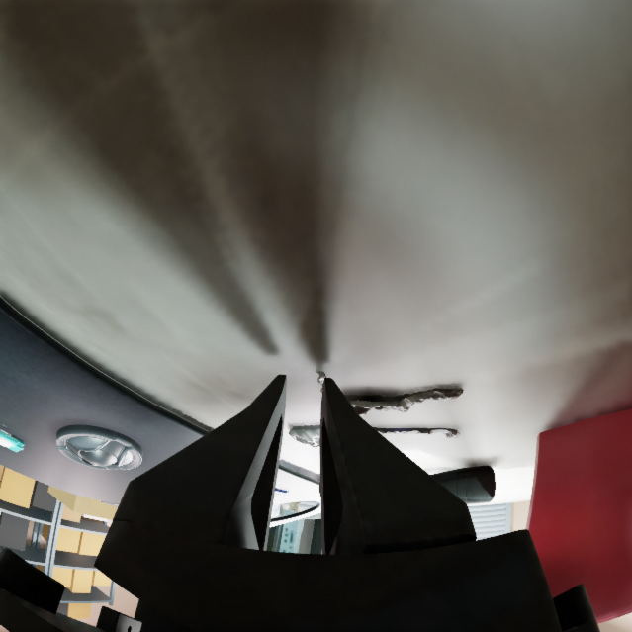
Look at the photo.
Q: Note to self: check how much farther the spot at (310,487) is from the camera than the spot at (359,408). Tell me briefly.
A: Roughly 28.9 cm farther from the camera.
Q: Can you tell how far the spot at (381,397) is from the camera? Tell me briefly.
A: 12.7 cm, roughly.
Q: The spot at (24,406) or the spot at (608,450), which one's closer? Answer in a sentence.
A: The spot at (608,450) is closest.
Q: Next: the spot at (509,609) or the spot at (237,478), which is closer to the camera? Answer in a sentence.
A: It looks like the spot at (509,609) is nearer.
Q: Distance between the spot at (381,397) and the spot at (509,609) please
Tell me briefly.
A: Roughly 10.4 cm in a straight line.
